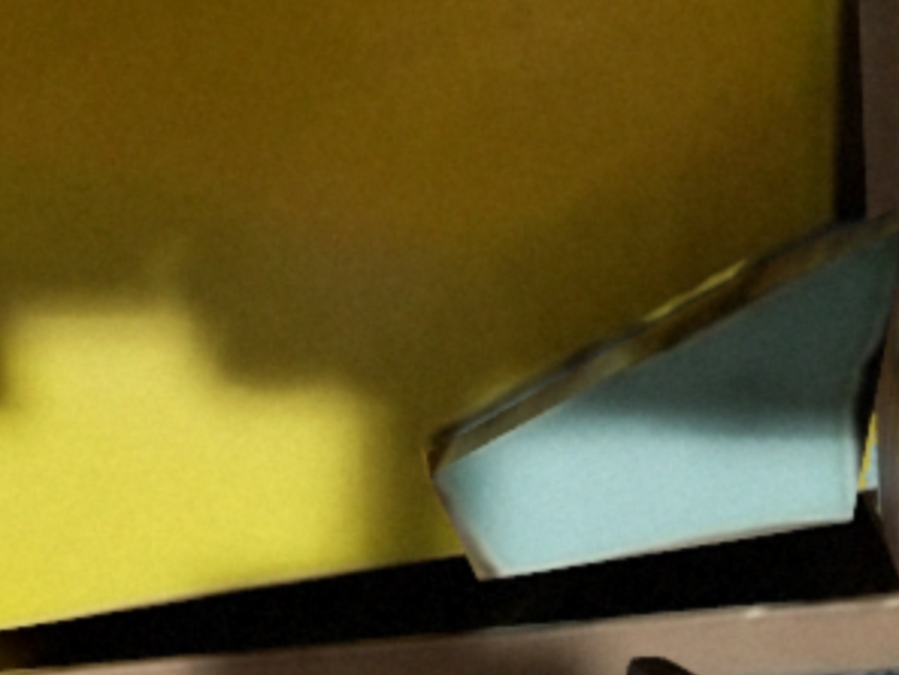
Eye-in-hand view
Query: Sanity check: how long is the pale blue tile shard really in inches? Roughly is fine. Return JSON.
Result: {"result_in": 2}
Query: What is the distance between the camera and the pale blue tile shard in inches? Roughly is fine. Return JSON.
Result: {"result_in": 7}
